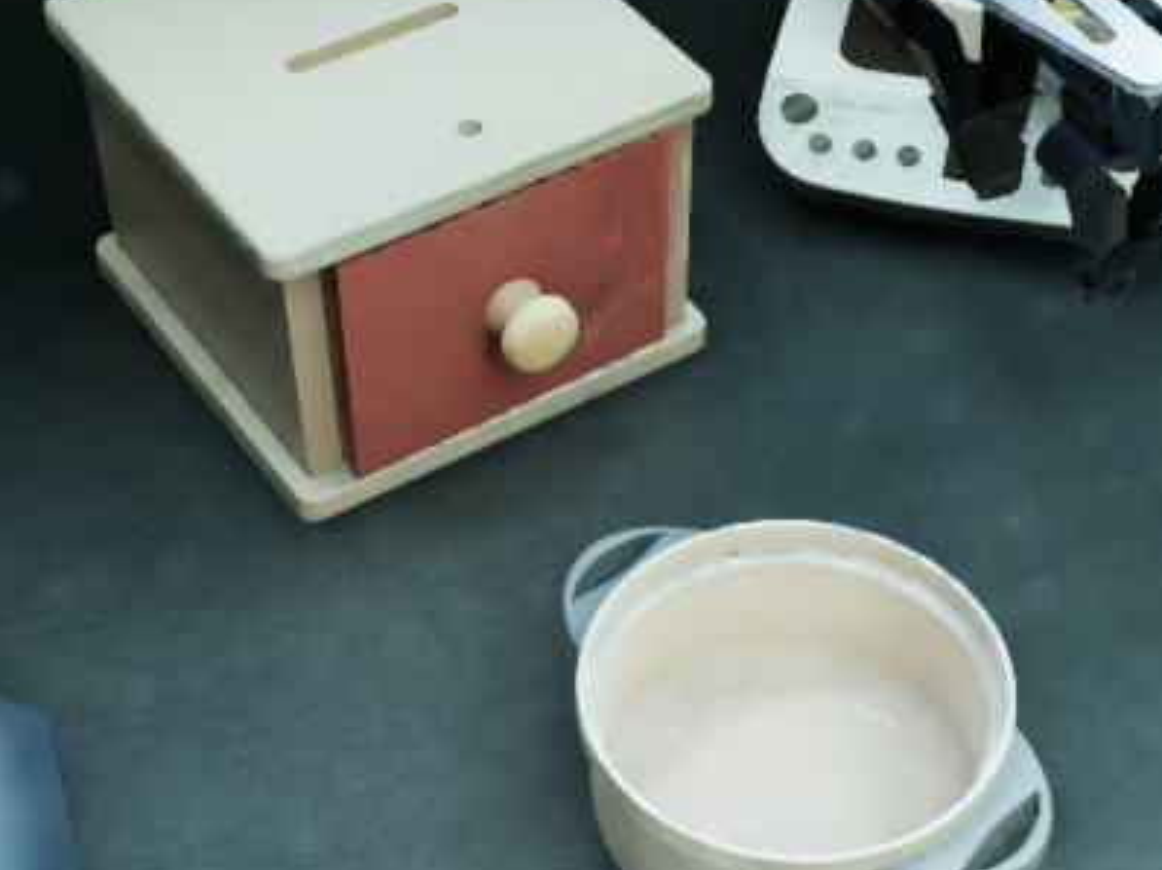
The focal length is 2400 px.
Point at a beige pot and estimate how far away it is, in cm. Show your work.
Position in the image: (769, 722)
Opposite edges: (590, 771), (1015, 683)
Size in pixels = √((1015 - 590)² + (771 - 683)²) = 434 px
True size ≈ 11.4 cm
Distance = focal length × true size / size in pixels = 2400 × 11.4 / 434 = 63.0 cm
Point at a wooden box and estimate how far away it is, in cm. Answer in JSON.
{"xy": [427, 132], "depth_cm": 68.8}
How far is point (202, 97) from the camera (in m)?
0.695
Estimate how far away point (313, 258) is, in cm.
65.5
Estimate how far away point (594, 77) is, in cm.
70.9
